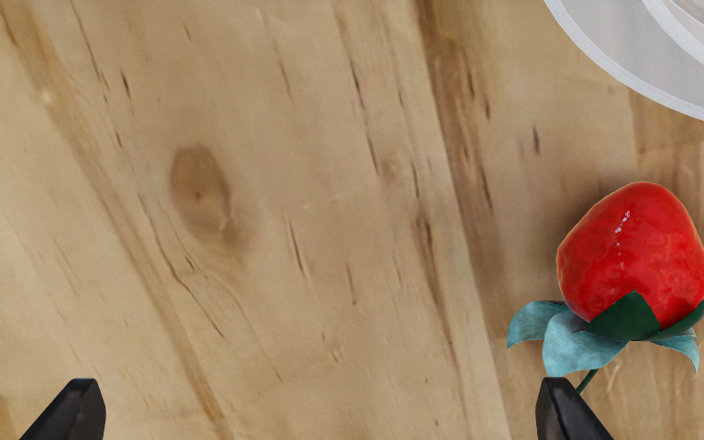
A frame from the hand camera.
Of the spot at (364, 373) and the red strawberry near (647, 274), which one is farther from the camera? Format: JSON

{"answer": "spot at (364, 373)"}

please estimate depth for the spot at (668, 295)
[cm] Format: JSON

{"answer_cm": 17.5}

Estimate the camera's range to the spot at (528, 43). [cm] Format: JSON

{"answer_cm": 18.2}

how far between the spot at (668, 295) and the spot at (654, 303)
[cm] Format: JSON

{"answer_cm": 0.4}

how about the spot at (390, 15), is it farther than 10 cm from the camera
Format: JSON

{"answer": true}

